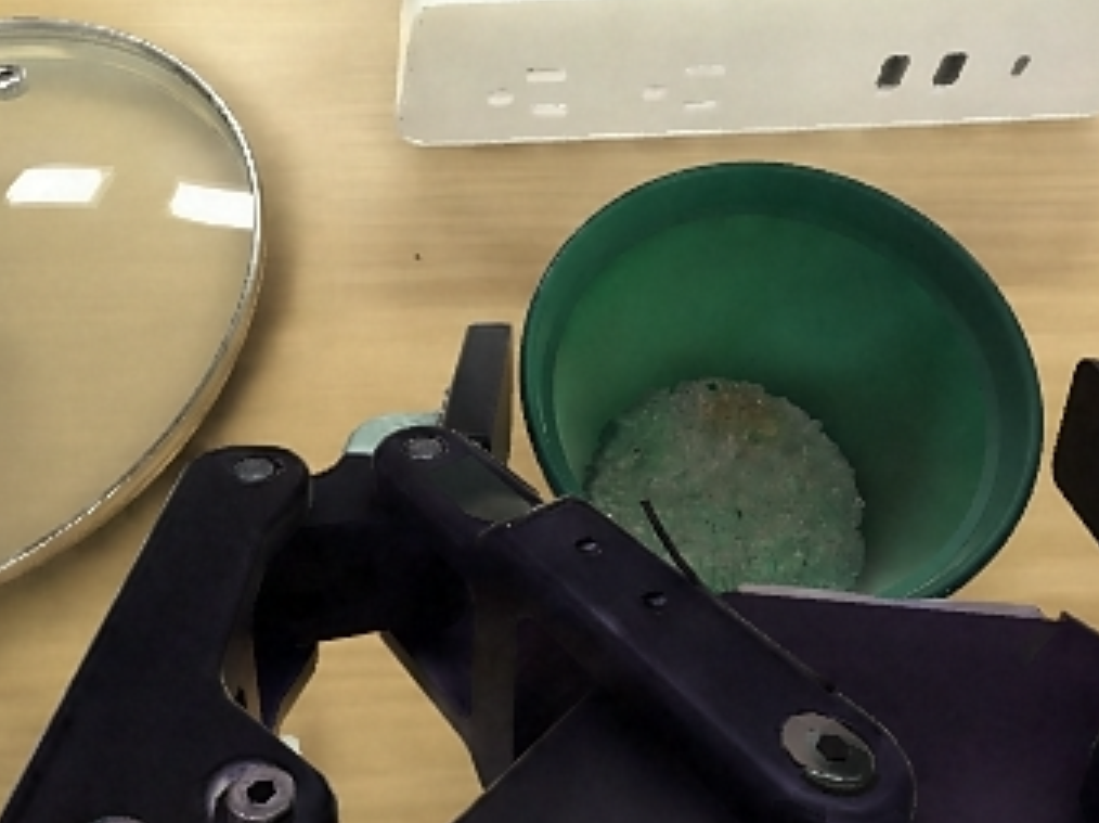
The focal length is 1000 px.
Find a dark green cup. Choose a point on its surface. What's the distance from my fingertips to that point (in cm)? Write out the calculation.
Where the fingertips would meet: pixel (769, 360), depth ≈ 17.1 cm
Dark green cup: pixel (869, 265), depth ≈ 16.9 cm
Forward = object depth − fingertip depth = 16.9 − 17.1 = -0.2 cm
Right of the fingertips ≈ 1.6 cm
Down from the fingertips ≈ -1.6 cm
Straight-line distance = √(forward² + right² + down²) = √((-0.2)² + 1.6² + (-1.6)²) = 2.3 cm
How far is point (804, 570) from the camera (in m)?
0.197
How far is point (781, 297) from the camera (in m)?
0.188
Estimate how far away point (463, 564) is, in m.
0.101
